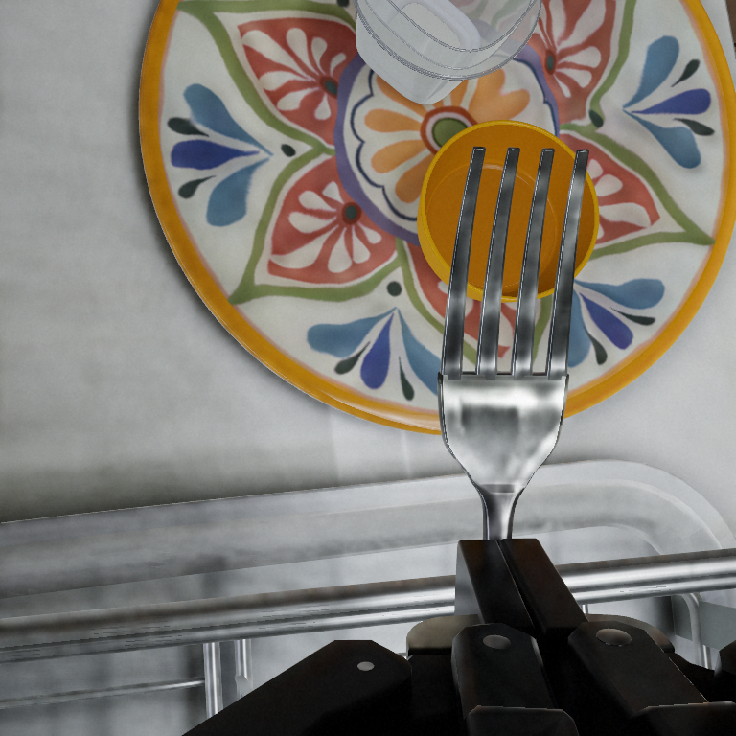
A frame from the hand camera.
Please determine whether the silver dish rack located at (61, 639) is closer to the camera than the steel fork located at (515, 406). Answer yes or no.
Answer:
no
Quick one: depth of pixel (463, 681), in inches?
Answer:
4.3 inches
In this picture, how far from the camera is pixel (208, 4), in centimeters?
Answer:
35.5 centimeters
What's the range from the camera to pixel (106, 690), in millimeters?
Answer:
307 millimeters
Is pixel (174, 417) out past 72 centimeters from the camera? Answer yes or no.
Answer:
no
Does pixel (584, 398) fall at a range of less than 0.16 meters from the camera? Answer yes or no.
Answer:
no
